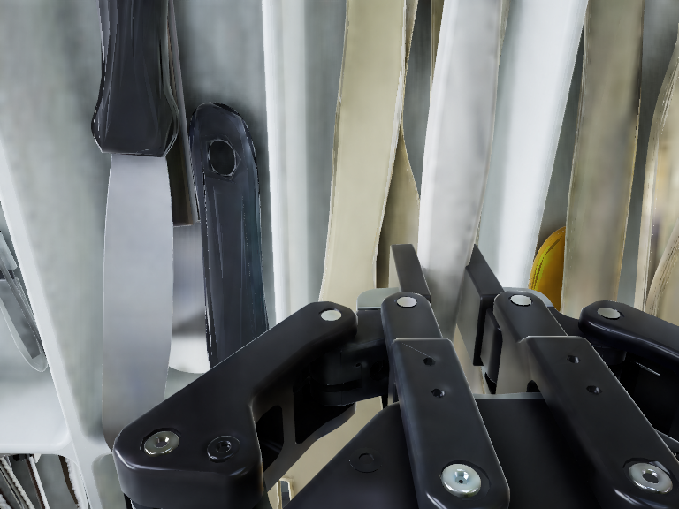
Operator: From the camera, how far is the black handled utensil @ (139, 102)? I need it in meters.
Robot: 0.178 meters
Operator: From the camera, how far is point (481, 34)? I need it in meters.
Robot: 0.129 meters
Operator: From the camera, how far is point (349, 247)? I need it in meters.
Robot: 0.196 meters
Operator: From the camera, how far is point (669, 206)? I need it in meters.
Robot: 0.200 meters
